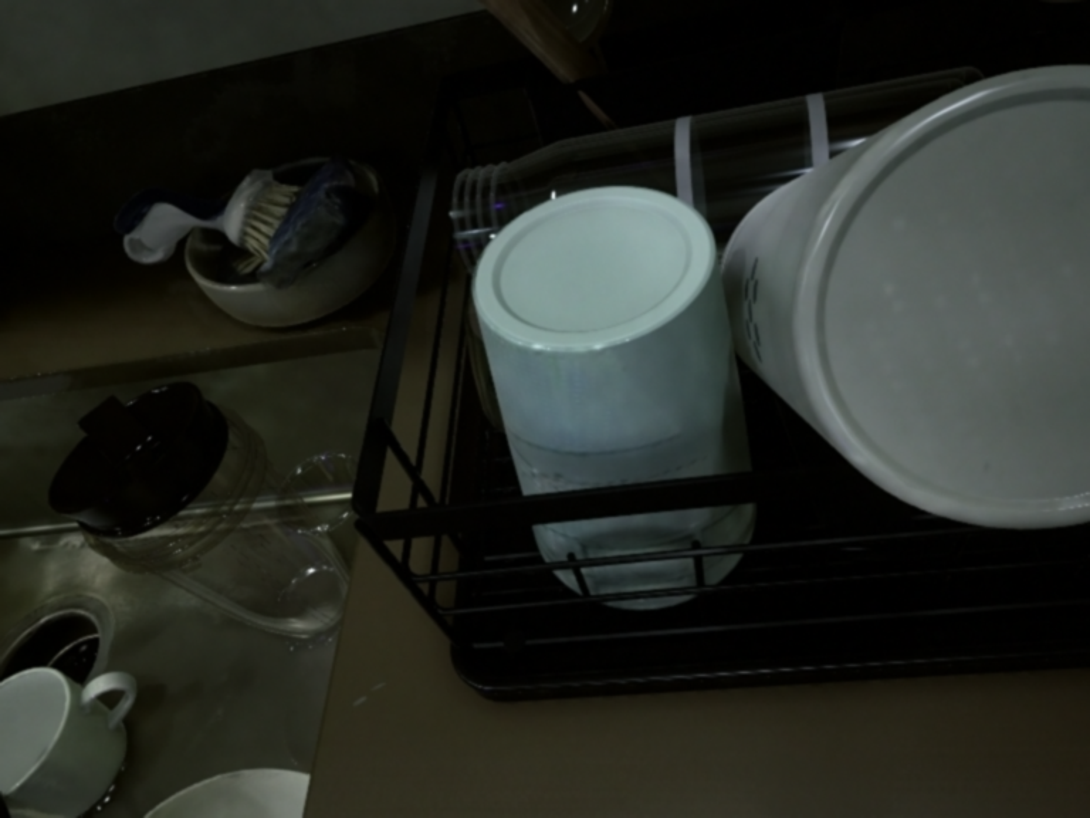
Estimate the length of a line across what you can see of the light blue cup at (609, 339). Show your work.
Actual span ≈ 6.8 cm
Endpoints: (488, 361), (728, 319)
Apparent span = √((728 - 488)² + (361 - 319)²) = 244 px
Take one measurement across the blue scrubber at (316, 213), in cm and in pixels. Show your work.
Actual span ≈ 8.4 cm
Endpoints: (256, 277), (354, 174)
Apparent span = √((354 - 256)² + (277 - 174)²) = 142 px
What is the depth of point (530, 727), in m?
0.274
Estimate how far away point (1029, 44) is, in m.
0.457
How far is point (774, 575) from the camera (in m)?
0.287
